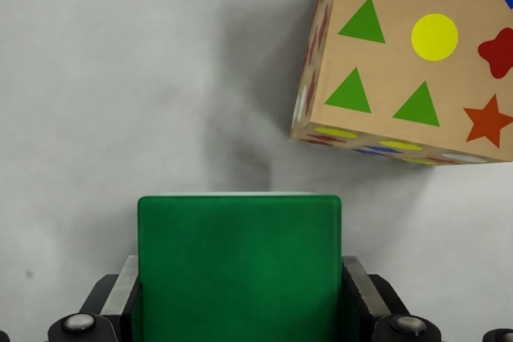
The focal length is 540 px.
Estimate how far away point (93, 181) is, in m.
0.193
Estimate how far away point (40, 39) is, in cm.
19.1
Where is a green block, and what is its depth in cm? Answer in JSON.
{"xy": [249, 300], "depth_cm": 13.0}
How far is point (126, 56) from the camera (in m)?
0.191
